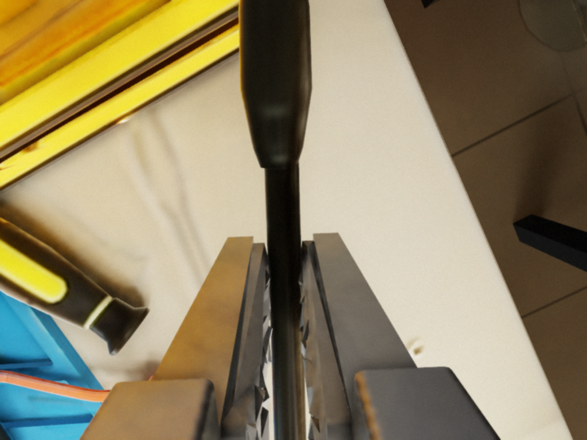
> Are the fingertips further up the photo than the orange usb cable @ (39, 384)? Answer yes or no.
yes
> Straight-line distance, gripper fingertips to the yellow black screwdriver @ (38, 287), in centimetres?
8.7 centimetres
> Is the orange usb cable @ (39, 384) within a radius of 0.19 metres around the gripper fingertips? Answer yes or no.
yes
